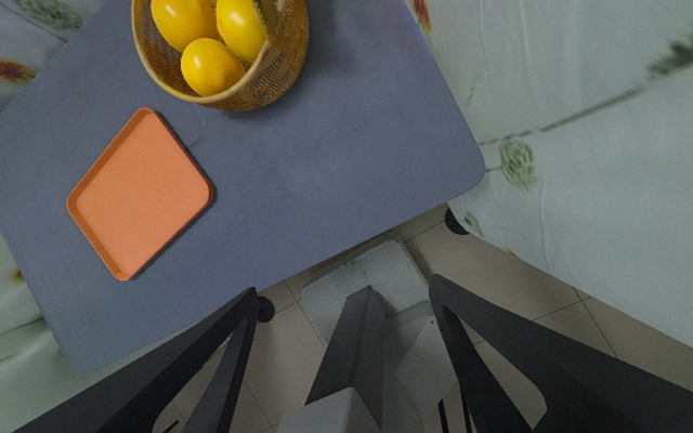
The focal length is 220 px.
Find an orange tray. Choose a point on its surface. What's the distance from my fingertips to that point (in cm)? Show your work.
Where the fingertips would meet: at (343, 290), depth: about 11.2 cm
Orange tray: at (158, 176), depth: about 41.1 cm
Forward = object depth - fingertip depth = 41.1 - 11.2 = 29.9 cm
Right of the fingertips: about -35.5 cm
Down from the fingertips: about -11.3 cm
Distance = sqrt(forward^2 + right^2 + down^2) = sqrt(29.9^2 + (-35.5)^2 + (-11.3)^2) = 47.8 cm
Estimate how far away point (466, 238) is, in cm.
101.7
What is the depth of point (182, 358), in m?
0.061
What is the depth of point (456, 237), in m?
1.025
